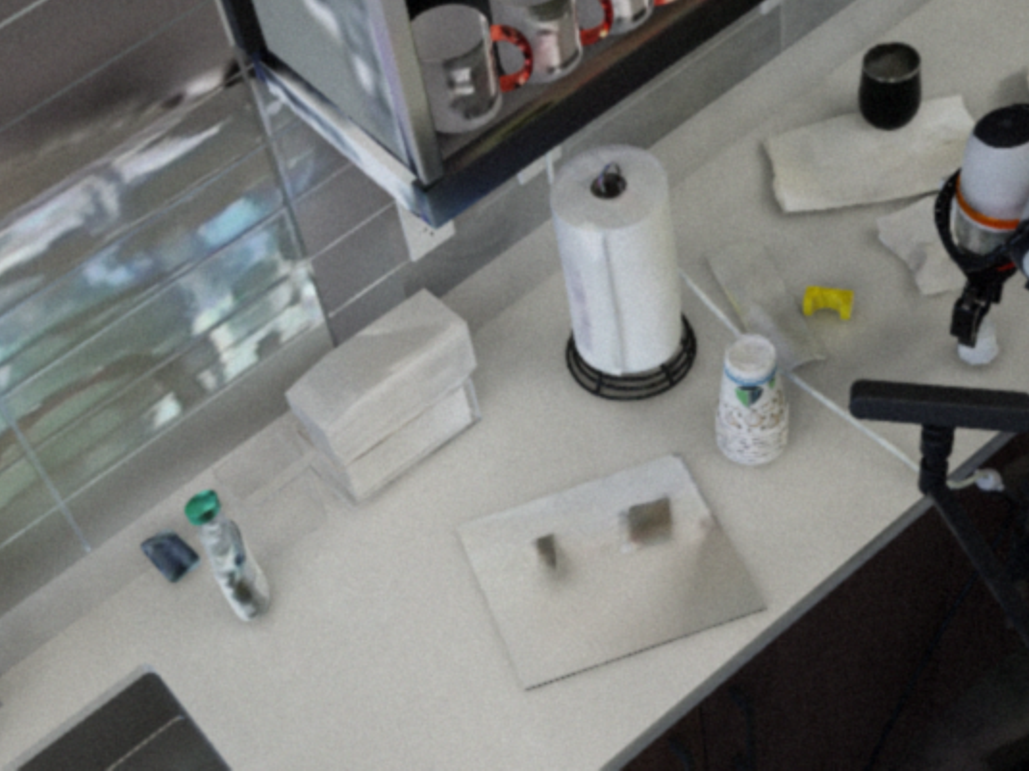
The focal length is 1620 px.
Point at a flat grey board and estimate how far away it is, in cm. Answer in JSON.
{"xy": [579, 564], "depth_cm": 199.6}
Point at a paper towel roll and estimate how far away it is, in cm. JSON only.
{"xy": [601, 248], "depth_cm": 192.6}
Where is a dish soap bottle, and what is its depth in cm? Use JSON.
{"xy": [254, 591], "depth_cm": 199.4}
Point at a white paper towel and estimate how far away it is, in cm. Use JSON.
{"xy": [801, 160], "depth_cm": 234.3}
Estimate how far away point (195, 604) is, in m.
2.075
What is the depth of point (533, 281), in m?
2.291
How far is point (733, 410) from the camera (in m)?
1.982
